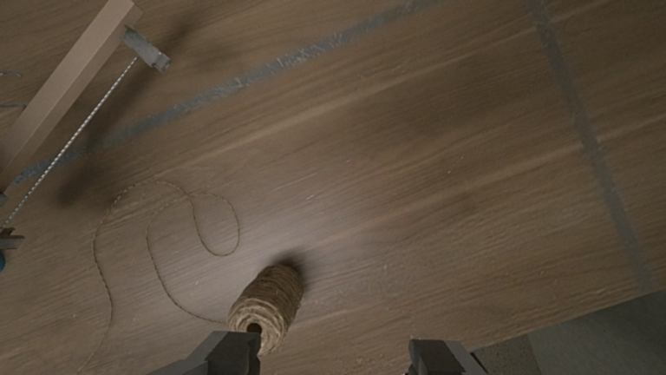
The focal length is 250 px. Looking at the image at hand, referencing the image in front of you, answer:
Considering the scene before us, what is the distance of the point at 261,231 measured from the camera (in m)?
0.36

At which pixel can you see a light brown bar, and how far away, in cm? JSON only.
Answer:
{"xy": [37, 127], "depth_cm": 26.8}

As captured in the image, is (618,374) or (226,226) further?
(618,374)

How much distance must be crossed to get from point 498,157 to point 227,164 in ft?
1.25

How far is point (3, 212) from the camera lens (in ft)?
1.24

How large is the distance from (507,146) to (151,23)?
21.19 inches

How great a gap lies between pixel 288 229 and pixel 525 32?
1.395 ft

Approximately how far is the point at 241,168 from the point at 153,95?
16.9 centimetres

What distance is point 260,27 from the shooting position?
35.5 centimetres

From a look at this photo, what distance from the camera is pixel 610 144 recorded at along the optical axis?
0.34m

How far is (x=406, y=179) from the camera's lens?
1.145 ft

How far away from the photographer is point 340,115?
1.154 feet

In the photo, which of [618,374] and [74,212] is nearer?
[74,212]

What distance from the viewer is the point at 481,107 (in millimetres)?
342

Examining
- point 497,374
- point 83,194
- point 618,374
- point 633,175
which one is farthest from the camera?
point 497,374

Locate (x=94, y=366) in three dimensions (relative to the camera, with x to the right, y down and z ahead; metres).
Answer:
(-0.360, 0.271, 0.376)

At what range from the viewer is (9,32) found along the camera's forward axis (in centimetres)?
37.3

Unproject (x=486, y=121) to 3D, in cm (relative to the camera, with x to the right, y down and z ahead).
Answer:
(21.2, -9.0, 34.2)
